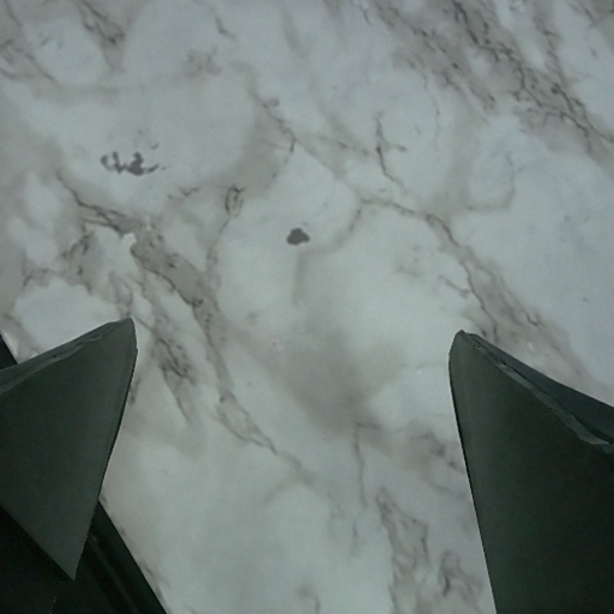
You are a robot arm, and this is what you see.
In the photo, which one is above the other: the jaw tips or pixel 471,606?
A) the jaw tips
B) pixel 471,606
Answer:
A
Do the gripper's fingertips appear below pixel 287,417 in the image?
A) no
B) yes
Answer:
A
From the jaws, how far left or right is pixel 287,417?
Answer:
0.006 m to the left.
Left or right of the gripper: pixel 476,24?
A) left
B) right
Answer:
B
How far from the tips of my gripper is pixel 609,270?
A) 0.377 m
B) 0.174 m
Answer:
B
